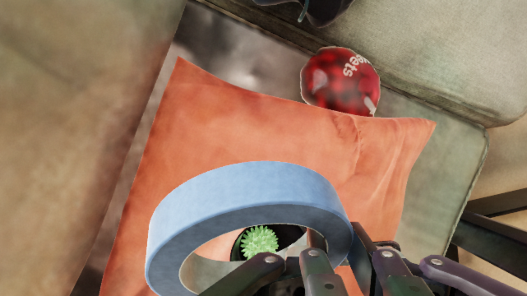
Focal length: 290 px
The green spiky ball sits 0.133 metres from the gripper's fingertips.
